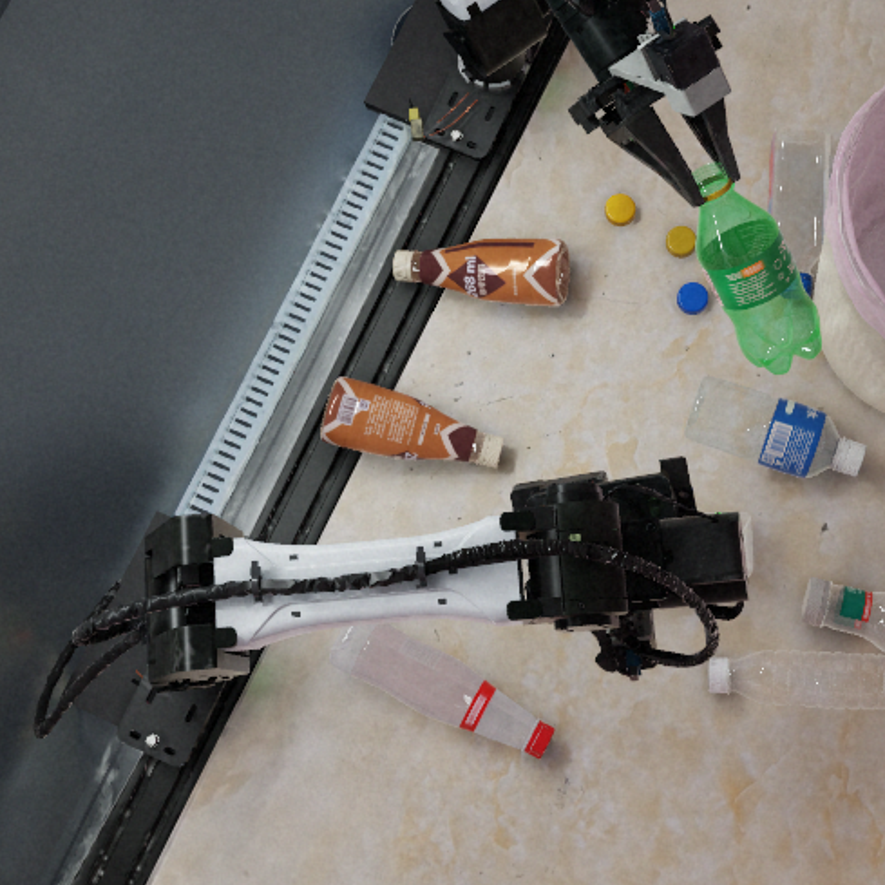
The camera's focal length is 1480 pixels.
What is the real-world size of the clear plastic bottle seen at (802, 449) at its longest?
a. 14 centimetres b. 21 centimetres c. 10 centimetres
Answer: a
From this photo, how wide is the green plastic bottle seen at (737, 225)?
a. 4 centimetres b. 2 centimetres c. 6 centimetres
Answer: c
How wide is the clear plastic bottle seen at (802, 449) where the fingers would close on it?
a. 3 centimetres b. 6 centimetres c. 12 centimetres d. 25 centimetres
Answer: b
How long is the green plastic bottle seen at (737, 225), measured along its longest visible side?
a. 15 centimetres b. 28 centimetres
Answer: a
Out of the clear plastic bottle seen at (802, 449) and the green plastic bottle seen at (737, 225), which one is the farther away?
a. the clear plastic bottle b. the green plastic bottle
Answer: a
